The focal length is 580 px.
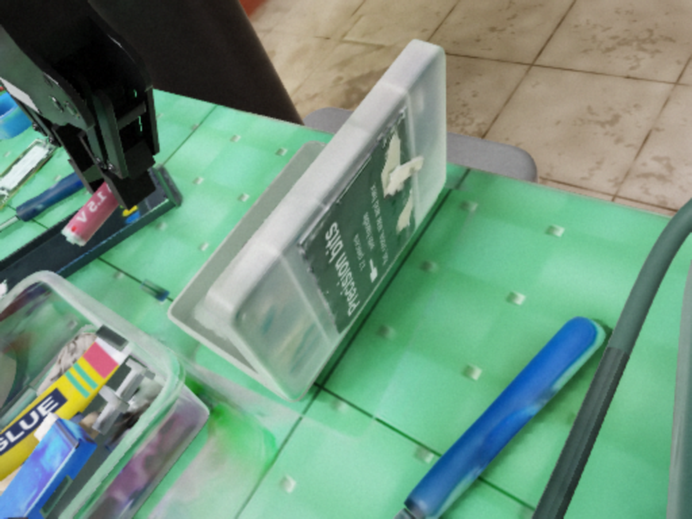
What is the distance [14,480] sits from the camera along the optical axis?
222mm

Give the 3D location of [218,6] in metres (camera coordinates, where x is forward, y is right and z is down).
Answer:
(0.551, -0.122, -0.241)

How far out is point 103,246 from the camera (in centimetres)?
33.2

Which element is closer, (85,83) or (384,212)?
(85,83)

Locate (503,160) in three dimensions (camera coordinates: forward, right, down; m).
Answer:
(0.883, 0.240, -0.152)

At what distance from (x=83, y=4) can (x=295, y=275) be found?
0.334 ft

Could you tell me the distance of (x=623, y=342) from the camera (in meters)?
0.15

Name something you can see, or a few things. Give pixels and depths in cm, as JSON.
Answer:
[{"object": "red battery", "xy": [95, 208], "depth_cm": 23.6}, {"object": "small blue screwdriver", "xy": [60, 191], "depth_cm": 37.7}]

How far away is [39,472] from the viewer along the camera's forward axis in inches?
8.60

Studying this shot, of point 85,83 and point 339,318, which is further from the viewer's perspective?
point 339,318

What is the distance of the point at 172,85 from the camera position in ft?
1.91

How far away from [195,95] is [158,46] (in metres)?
0.06

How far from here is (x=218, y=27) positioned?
1.828 ft

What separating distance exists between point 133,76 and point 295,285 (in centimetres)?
8.2

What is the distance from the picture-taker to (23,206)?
0.38 metres

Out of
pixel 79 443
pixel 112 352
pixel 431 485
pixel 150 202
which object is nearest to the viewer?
pixel 431 485

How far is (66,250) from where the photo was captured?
34.5 centimetres

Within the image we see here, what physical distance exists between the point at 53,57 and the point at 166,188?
0.593ft
